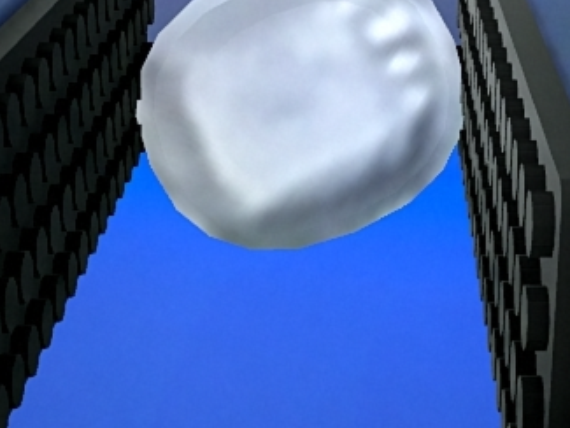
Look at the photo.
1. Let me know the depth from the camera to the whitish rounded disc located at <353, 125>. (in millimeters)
137 mm.
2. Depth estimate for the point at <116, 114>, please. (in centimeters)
11.5 cm.
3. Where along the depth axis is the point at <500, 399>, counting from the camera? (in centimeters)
8.1 cm.
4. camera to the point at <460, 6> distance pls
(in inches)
5.0 in.
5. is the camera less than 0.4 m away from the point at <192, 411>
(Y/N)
Y.
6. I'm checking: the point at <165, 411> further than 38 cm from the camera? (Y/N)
N.
